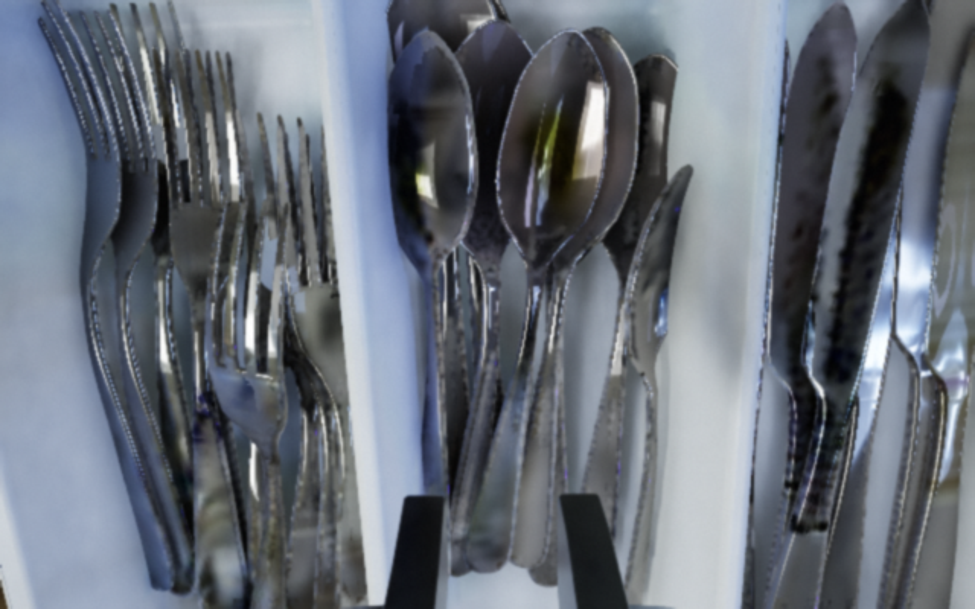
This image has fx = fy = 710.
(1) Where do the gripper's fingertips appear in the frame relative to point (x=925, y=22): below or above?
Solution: In the frame, the gripper's fingertips are below point (x=925, y=22).
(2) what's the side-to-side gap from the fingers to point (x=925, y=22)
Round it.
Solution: Estimate: 11 cm right.
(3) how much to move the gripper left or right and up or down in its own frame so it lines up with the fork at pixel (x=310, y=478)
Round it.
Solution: Move the gripper 6 cm left and 3 cm down.
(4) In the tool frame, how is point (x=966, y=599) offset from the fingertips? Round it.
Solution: The fingertips will meet point (x=966, y=599) after a gripper-frame move of 15 cm right, 8 cm down and 8 cm forward.
